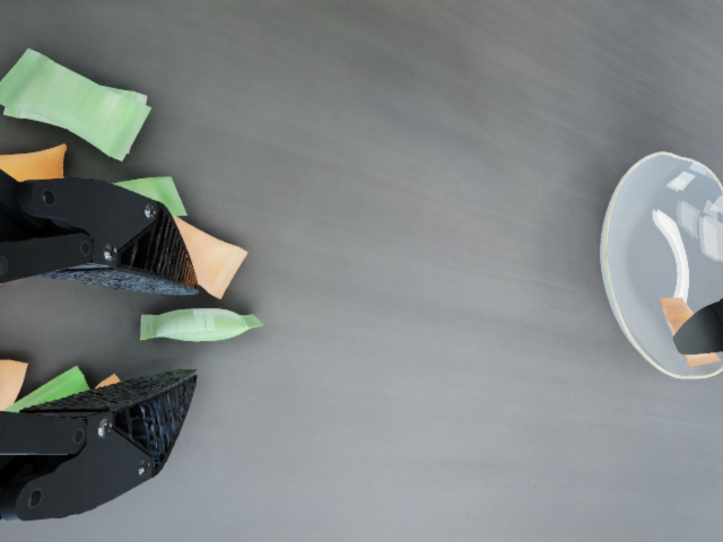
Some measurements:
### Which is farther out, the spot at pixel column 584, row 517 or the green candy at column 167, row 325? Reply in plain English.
For the spot at pixel column 584, row 517 versus the green candy at column 167, row 325, the deeper object is the spot at pixel column 584, row 517.

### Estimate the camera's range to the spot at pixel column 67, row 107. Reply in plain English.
As far as I can tell, the spot at pixel column 67, row 107 is 7.0 inches from the camera.

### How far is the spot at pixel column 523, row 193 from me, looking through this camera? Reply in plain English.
The spot at pixel column 523, row 193 lies at roughly 11.3 inches from the camera.

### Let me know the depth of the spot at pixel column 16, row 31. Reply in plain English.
The camera depth at the spot at pixel column 16, row 31 is 7.6 inches.

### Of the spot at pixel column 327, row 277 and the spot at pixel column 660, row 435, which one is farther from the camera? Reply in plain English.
Of the spot at pixel column 660, row 435 and the spot at pixel column 327, row 277, the more distant from the viewpoint is the spot at pixel column 660, row 435.

